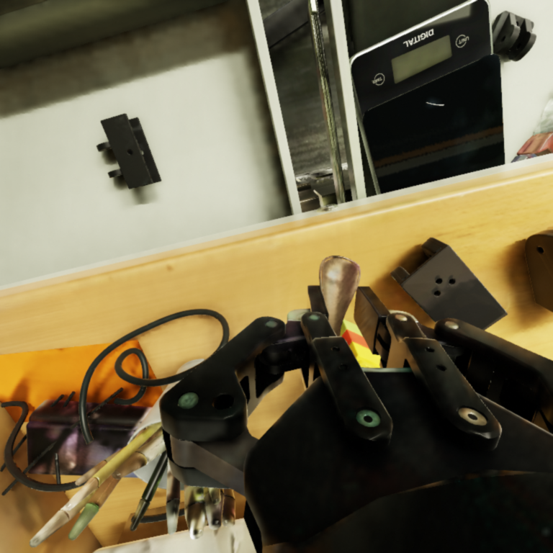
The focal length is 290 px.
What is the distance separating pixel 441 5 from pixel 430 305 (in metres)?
0.306

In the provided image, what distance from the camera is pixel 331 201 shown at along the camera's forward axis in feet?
1.320

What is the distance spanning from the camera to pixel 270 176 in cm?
38.2

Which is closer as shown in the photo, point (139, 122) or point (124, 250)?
point (139, 122)

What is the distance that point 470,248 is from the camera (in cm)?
25.6

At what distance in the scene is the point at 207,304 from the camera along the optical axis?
0.275m

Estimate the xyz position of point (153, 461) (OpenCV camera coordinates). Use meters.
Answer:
(-0.104, 0.156, 0.247)

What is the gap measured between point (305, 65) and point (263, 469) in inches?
47.39

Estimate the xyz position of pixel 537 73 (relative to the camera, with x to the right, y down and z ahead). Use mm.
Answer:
(300, -233, 335)

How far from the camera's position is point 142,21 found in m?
0.315

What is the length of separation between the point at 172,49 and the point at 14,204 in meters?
0.288

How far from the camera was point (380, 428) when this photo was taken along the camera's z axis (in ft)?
0.218

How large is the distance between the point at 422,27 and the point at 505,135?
17.2cm

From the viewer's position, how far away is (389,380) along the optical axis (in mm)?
91

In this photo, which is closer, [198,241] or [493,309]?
[493,309]

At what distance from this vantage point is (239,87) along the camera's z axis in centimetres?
34.6

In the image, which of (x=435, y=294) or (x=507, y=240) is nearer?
(x=435, y=294)
